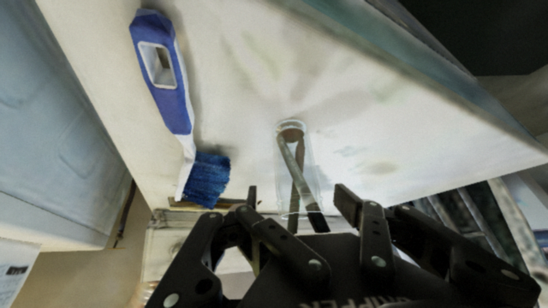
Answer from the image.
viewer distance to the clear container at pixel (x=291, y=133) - 183 mm.
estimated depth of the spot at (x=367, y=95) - 169 mm.
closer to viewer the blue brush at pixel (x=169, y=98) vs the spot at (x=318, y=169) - The blue brush at pixel (x=169, y=98).
